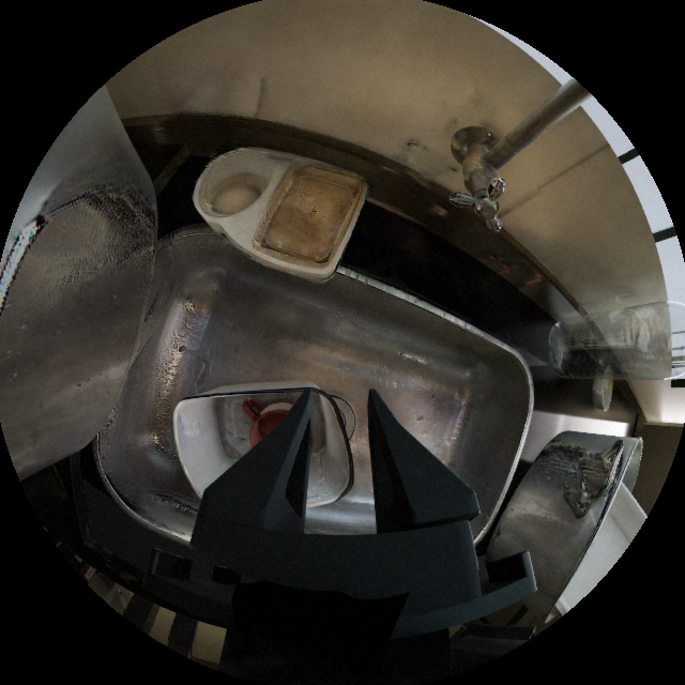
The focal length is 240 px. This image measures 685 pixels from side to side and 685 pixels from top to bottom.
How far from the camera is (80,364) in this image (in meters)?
0.089

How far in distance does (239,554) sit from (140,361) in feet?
1.015

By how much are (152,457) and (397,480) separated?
0.374 meters

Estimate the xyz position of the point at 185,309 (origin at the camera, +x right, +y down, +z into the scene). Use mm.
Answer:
(-222, -46, 291)

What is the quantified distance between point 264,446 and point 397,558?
0.052 meters

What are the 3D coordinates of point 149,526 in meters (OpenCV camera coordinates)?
(-0.229, 0.218, 0.161)

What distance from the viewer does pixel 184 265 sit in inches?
9.95

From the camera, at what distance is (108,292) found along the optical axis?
106 mm

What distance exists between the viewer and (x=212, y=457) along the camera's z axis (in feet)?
0.861

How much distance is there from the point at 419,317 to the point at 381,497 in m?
0.227

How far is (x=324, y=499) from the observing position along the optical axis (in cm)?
22.3

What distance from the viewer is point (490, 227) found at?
14.0 cm

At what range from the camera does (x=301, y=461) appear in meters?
0.101

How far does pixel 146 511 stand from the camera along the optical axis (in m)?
0.176

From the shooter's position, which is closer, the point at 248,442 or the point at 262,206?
the point at 262,206

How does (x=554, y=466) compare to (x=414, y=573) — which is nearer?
(x=414, y=573)

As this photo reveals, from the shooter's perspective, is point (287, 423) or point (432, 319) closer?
point (287, 423)
